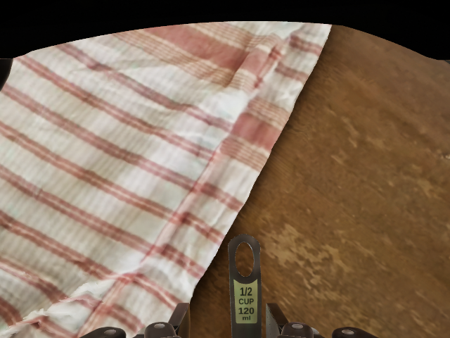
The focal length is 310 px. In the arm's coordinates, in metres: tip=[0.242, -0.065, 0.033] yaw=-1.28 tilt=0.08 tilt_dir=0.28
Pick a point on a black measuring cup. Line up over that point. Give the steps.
Black measuring cup: pixel (245, 307)
Where the gripper would land: (227, 295)
Error right in the image: about 0.011 m
Error up in the image: about 0.000 m
Image right, in the arm's axes = (cos(yaw), sin(yaw)) = (cos(-1.28), sin(-1.28)) = (0.287, -0.958)
Image up, in the arm's axes = (-sin(yaw), cos(yaw)) = (0.958, 0.287)
Move = error right * image right + error up * image up = 0.011 * (0.287, -0.958) + 0.000 * (0.958, 0.287) = (0.003, -0.011) m
Target = tip + move = (0.242, -0.065) + (0.003, -0.011) = (0.245, -0.076) m
Distance to move = sqrt(0.003^2 + (-0.011)^2) = 0.011 m
Lined up to begin with (within 0.02 m)? 0.011 < 0.02, so yes
